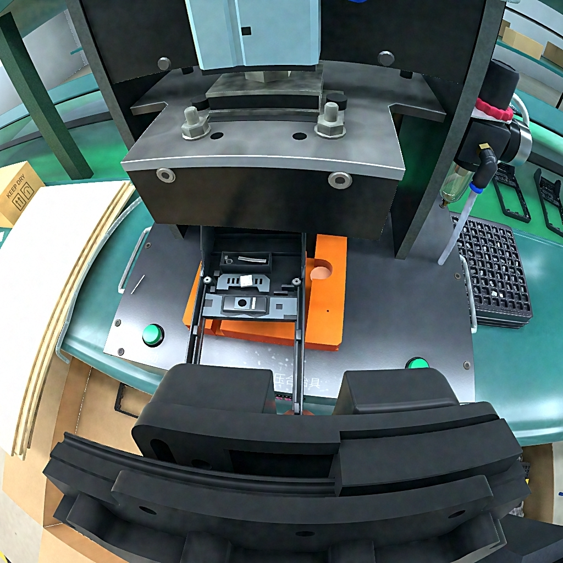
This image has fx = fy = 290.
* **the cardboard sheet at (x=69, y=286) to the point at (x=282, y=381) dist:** 352 mm.
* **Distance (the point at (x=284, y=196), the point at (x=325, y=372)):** 137 mm.
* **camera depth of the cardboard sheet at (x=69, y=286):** 345 mm.
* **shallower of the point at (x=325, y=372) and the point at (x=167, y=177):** The point at (x=167, y=177).
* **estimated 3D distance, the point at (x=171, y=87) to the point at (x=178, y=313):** 182 mm.
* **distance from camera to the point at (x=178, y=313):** 236 mm.
